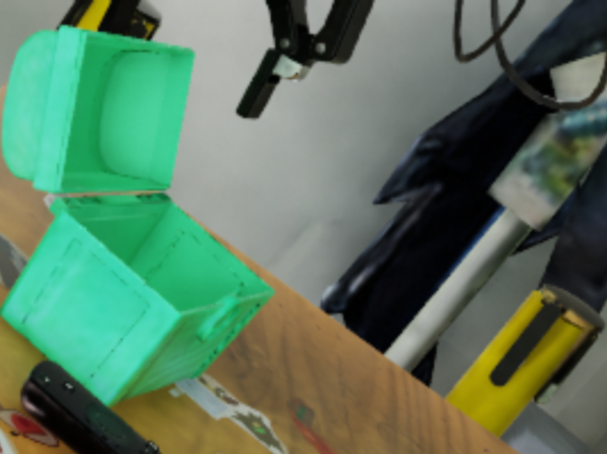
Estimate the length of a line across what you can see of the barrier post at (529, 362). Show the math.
True size ≈ 7.1 cm
Edge pixels: (497, 336), (558, 386)
Apparent size = √((558 − 497)² + (386 − 336)²) = 79 px
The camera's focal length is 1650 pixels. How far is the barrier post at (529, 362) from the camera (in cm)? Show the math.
Distance from the camera = focal length × true size ÷ apparent size = 1650 × 7.1 ÷ 79 = 148.3 cm
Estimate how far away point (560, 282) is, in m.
2.58
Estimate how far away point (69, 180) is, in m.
0.78
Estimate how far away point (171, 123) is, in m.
0.86
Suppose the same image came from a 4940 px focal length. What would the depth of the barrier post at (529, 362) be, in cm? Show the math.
Distance from the camera = focal length × true size ÷ apparent size = 4940 × 7.1 ÷ 79 = 444.0 cm
